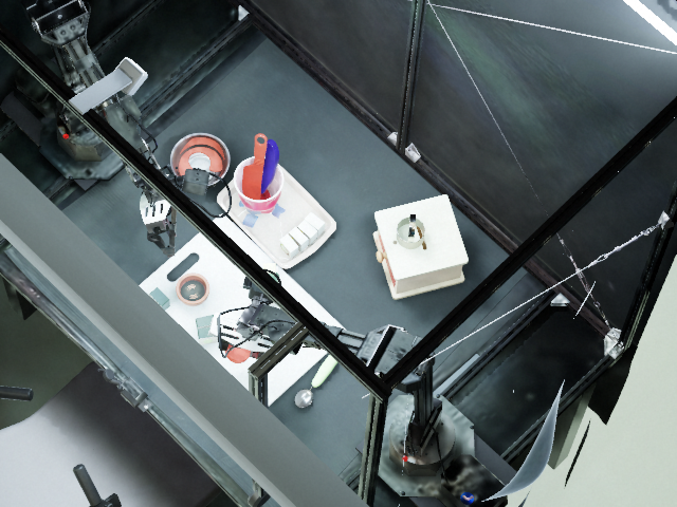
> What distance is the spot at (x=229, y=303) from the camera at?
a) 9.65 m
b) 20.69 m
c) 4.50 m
c) 4.50 m
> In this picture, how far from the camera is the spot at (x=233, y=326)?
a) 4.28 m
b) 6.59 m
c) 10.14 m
a) 4.28 m
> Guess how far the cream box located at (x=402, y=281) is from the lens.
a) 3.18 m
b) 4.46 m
b) 4.46 m
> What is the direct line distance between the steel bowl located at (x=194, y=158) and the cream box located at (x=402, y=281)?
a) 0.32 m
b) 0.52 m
b) 0.52 m
